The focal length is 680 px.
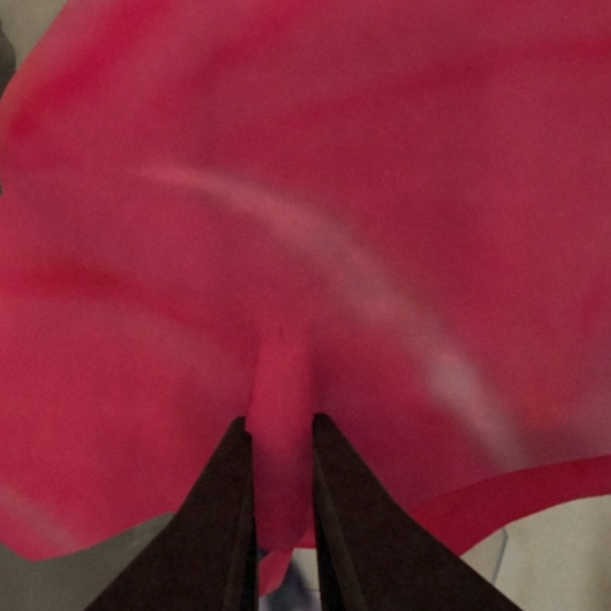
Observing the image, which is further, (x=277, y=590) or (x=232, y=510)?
(x=277, y=590)

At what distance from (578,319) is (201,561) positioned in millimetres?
69

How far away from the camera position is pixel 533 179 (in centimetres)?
10.4

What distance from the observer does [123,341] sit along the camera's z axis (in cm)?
14.1

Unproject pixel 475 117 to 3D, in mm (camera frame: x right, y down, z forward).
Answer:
(25, -28, 100)

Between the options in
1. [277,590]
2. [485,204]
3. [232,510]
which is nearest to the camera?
[232,510]

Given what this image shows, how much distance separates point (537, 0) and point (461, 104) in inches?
0.69

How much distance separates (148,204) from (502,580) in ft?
0.90

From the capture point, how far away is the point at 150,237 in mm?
111

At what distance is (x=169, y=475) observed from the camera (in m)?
0.15

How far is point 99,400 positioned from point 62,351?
0.01m

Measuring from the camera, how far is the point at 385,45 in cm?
9.5

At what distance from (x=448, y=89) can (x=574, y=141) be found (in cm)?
2.0

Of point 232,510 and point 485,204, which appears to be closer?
point 232,510

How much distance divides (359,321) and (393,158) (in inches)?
1.06

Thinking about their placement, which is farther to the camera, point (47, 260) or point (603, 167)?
point (47, 260)

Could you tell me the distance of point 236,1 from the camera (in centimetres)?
9.2

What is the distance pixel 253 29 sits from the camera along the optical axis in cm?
9.3

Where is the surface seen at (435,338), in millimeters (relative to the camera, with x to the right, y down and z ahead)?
(21, 5, 117)

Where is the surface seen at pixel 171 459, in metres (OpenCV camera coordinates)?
(-0.029, 0.032, 0.149)

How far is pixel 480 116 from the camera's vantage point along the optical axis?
10.0 cm

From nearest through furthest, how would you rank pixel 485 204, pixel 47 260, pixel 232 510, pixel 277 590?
pixel 232 510, pixel 485 204, pixel 47 260, pixel 277 590

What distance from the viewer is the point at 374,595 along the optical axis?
0.216ft
